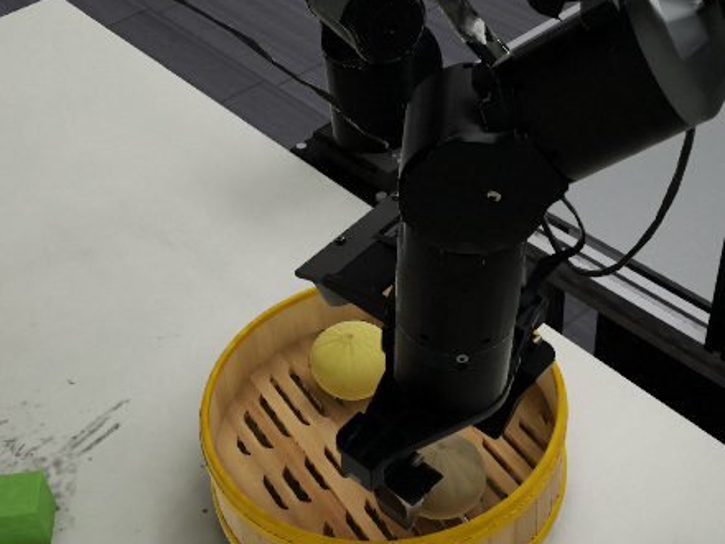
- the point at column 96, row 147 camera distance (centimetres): 97.5
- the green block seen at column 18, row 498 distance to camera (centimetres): 64.1
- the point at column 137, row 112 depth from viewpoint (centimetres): 101.2
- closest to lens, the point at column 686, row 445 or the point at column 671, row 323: point at column 686, row 445
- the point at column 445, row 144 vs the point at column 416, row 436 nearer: point at column 445, row 144
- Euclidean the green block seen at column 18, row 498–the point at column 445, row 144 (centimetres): 37.8
